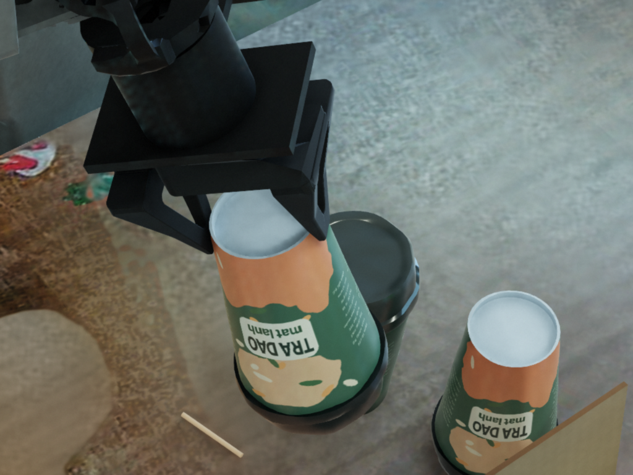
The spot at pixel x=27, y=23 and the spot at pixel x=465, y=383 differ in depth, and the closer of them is the spot at pixel x=27, y=23.
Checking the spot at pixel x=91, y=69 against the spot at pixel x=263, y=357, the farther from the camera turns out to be the spot at pixel x=91, y=69.
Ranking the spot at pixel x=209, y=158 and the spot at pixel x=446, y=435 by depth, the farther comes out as the spot at pixel x=446, y=435.
